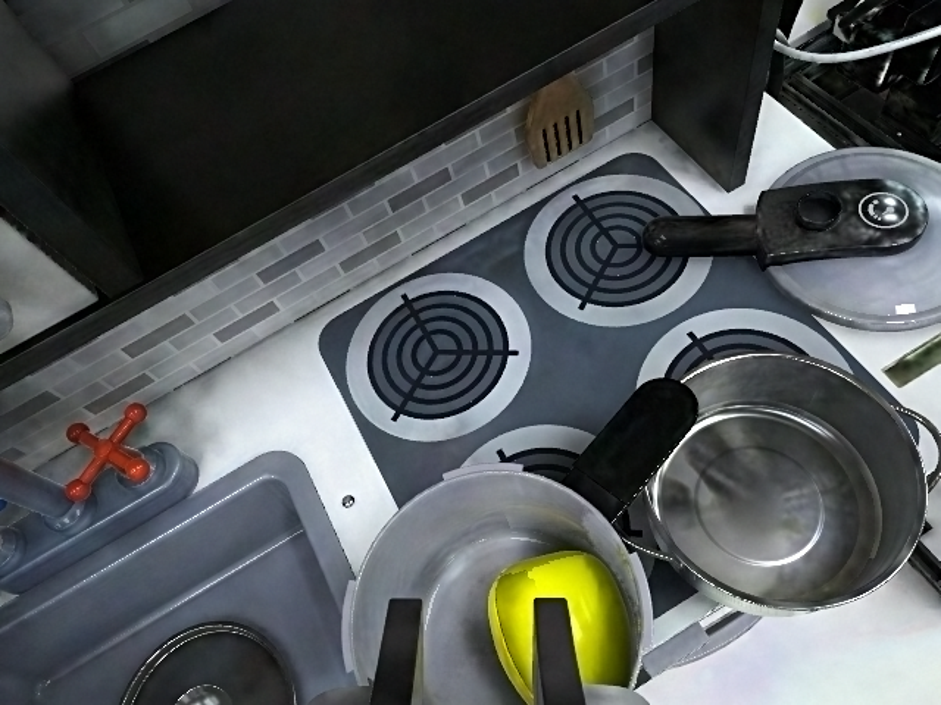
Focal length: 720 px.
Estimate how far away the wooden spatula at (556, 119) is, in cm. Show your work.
Real size ~ 4.8 cm
Opposite edges: (524, 138), (592, 99)
Size in pixels = sqrt((592 - 524)**2 + (138 - 99)**2) = 78 px
Depth = focal length * real size / size in pixels = 720 * 4.8 / 78 = 44.3 cm
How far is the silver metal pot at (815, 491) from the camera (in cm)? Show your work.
Real size ~ 12.3 cm
Opposite edges: (732, 609), (839, 367)
Size in pixels = sqrt((839 - 732)**2 + (609 - 367)**2) = 265 px
Depth = focal length * real size / size in pixels = 720 * 12.3 / 265 = 33.4 cm
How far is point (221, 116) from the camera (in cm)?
27.4
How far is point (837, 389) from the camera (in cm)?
34.8
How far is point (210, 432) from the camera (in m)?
0.46
